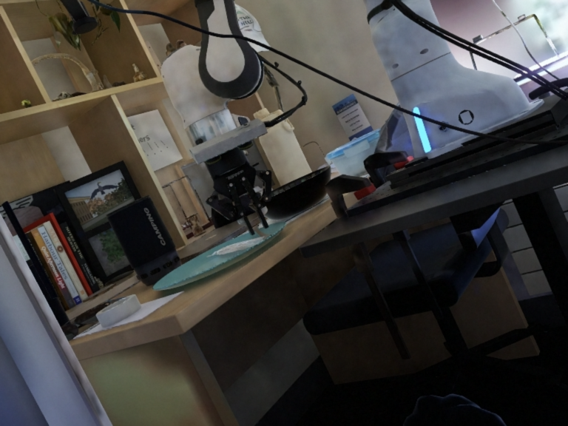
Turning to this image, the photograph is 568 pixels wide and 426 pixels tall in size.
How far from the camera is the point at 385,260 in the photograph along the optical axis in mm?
1779

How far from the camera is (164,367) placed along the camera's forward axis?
91.4cm

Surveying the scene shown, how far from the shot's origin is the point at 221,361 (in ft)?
6.22

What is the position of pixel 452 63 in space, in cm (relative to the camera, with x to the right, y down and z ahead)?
(27.5, -24.4, 99.4)

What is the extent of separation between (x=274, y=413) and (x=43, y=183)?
1.09 metres

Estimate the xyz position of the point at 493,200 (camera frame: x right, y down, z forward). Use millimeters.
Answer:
(258, -15, 751)

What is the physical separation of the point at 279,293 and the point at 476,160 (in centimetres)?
135.6

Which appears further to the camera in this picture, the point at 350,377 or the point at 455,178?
the point at 350,377

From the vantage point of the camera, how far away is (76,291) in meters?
1.46

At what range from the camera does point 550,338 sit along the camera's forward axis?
1864mm

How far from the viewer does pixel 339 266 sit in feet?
7.05

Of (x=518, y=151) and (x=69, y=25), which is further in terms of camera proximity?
(x=69, y=25)

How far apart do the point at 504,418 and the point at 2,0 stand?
1.66m

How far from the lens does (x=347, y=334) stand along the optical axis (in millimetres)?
2234

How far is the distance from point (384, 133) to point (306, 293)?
110.8cm

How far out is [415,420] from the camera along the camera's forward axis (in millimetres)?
1488

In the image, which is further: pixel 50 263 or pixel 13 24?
pixel 13 24
